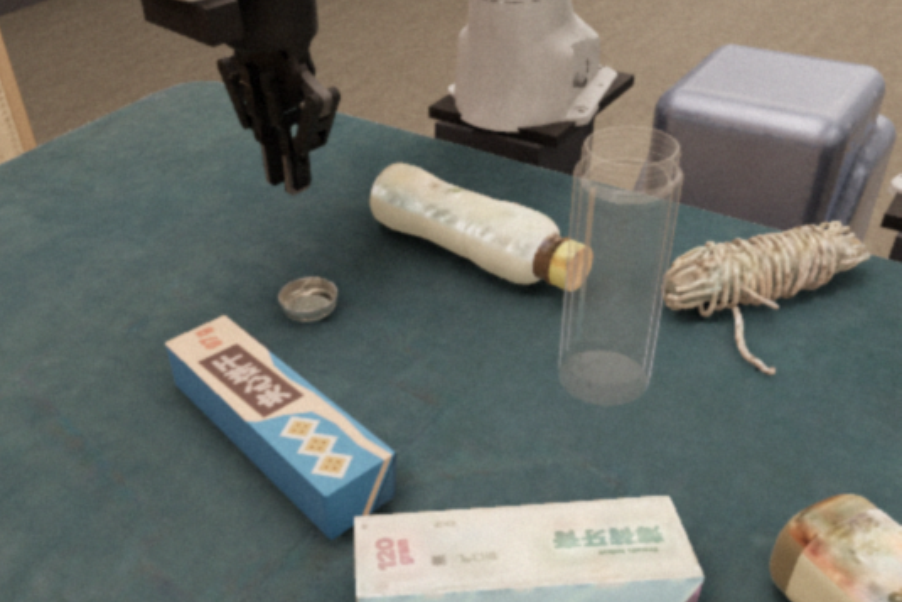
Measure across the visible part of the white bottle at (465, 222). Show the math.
Actual size ~ 5.5 cm
Edge pixels: (455, 252), (477, 193)
Size in pixels = sqrt((477 - 455)**2 + (252 - 193)**2) = 63 px
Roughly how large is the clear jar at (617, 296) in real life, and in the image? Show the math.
Actual size ~ 19.8 cm
Edge pixels: (609, 406), (632, 125)
Size in pixels = sqrt((632 - 609)**2 + (406 - 125)**2) = 282 px
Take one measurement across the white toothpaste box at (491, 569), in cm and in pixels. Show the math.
Actual size ~ 18.7 cm
Edge pixels: (356, 577), (696, 557)
Size in pixels = sqrt((696 - 356)**2 + (577 - 557)**2) = 341 px
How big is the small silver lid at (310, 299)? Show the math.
Actual size ~ 5.0 cm
Edge pixels: (278, 299), (335, 299)
Size in pixels = 335 - 278 = 57 px
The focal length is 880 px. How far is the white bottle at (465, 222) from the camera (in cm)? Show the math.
Depth = focal length * actual size / size in pixels = 880 * 5.5 / 63 = 76.8 cm
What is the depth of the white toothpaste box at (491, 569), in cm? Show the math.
Depth = focal length * actual size / size in pixels = 880 * 18.7 / 341 = 48.3 cm
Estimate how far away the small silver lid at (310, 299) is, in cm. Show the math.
Depth = focal length * actual size / size in pixels = 880 * 5.0 / 57 = 77.2 cm
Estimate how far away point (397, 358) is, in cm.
70.1
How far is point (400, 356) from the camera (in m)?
0.703
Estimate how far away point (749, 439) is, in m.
0.604
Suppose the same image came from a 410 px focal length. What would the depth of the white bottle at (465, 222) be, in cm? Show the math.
Depth = focal length * actual size / size in pixels = 410 * 5.5 / 63 = 35.8 cm
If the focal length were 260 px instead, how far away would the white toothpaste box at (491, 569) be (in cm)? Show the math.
Depth = focal length * actual size / size in pixels = 260 * 18.7 / 341 = 14.3 cm
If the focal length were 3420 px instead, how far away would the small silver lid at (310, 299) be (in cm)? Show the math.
Depth = focal length * actual size / size in pixels = 3420 * 5.0 / 57 = 300.0 cm
